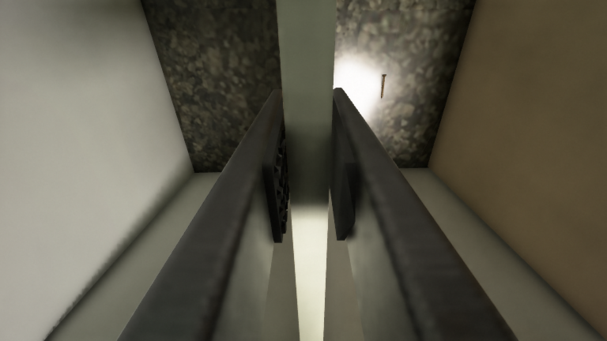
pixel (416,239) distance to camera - 2.6 centimetres.
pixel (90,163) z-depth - 18.5 centimetres.
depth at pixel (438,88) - 28.7 centimetres.
